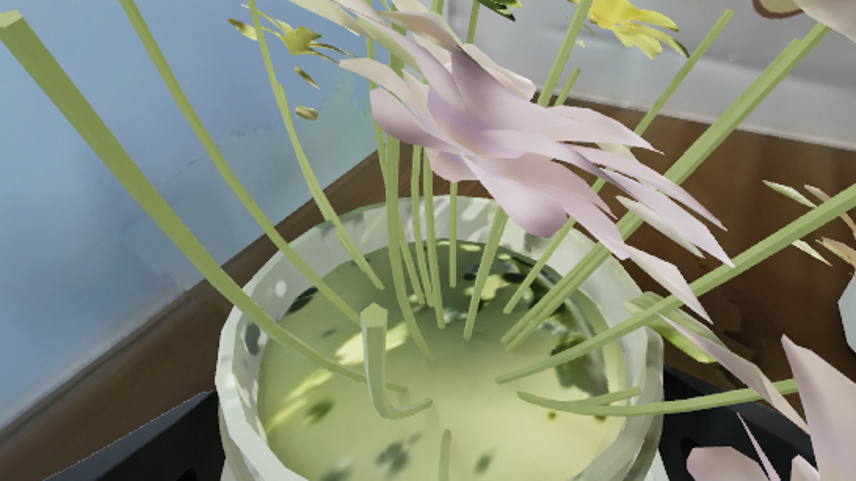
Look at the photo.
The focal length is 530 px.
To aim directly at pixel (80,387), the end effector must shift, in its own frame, down.
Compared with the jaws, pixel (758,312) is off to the right.
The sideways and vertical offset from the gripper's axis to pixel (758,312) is 13.1 cm to the right and 3.5 cm down.
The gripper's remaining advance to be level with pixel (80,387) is 6.8 cm.
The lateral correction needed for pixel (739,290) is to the right.
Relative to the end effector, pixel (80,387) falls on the left.
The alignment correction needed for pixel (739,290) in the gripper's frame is 12.9 cm to the right and 3.2 cm down.
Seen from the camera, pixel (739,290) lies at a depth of 22.2 cm.
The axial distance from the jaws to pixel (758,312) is 8.8 cm.
